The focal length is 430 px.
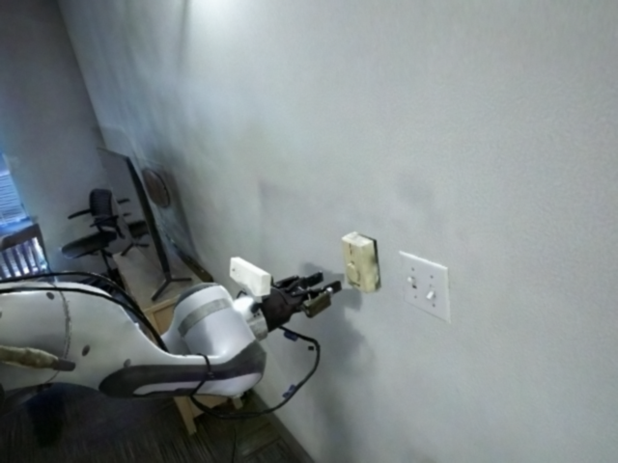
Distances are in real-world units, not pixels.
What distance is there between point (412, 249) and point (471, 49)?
358 mm

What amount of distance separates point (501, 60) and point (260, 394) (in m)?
1.998

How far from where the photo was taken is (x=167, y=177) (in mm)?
2252

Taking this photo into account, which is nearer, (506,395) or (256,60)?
(506,395)

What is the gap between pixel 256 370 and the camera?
629mm

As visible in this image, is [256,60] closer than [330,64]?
No

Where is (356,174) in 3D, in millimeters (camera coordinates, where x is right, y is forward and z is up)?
(96, 862, 115)

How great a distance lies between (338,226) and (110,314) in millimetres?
586

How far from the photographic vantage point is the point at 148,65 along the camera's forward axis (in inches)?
73.14

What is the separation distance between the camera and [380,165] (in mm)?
791

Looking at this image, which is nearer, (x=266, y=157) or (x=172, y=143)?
(x=266, y=157)

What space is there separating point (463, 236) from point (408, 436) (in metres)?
0.611

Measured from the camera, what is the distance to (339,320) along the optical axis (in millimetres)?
1144

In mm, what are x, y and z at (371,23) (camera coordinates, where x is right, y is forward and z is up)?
(101, 695, 337)

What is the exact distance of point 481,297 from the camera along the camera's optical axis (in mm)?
692

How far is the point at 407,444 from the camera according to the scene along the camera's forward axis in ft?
3.496

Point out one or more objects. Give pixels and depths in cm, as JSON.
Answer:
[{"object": "light switch plate", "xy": [408, 266], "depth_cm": 81.3}, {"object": "dark flat panel", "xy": [132, 211], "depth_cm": 219.5}, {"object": "beige thermostat", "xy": [354, 242], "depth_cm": 88.4}]

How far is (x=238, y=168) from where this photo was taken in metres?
1.378
